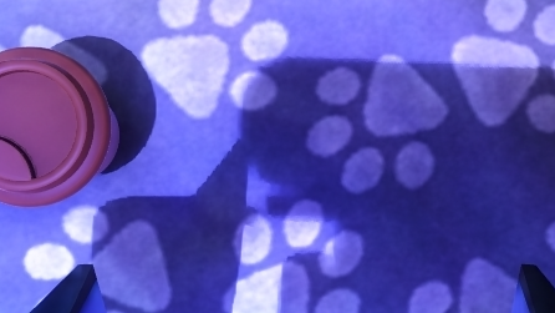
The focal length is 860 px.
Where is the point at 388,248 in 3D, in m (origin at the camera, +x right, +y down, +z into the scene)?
(0.027, 0.023, 0.210)

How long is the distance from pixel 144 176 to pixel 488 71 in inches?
3.49

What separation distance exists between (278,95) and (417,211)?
45 millimetres

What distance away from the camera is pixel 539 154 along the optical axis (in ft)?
0.671

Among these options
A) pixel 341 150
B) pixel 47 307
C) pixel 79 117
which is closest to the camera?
pixel 47 307

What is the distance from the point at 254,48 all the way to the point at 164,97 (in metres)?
0.025

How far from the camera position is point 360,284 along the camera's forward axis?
8.24 inches

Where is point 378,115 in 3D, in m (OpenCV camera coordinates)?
(0.025, -0.010, 0.213)

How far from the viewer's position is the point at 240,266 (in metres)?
0.210

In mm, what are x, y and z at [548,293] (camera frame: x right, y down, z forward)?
(35, 18, 107)

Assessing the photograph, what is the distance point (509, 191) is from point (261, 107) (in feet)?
0.212

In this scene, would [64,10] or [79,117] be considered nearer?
[79,117]

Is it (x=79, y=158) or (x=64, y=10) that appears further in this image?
(x=64, y=10)

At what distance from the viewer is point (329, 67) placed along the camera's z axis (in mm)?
215

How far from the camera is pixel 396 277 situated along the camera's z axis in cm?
20.9

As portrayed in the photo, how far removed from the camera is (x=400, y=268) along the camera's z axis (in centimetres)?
20.9

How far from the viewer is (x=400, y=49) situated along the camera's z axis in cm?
21.3

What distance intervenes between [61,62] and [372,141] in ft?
0.250

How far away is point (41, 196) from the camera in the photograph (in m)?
0.182

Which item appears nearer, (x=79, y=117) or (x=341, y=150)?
(x=79, y=117)

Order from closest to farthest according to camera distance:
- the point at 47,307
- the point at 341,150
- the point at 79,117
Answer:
1. the point at 47,307
2. the point at 79,117
3. the point at 341,150

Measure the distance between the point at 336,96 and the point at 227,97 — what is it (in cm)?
2.7

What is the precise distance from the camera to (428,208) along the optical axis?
210mm
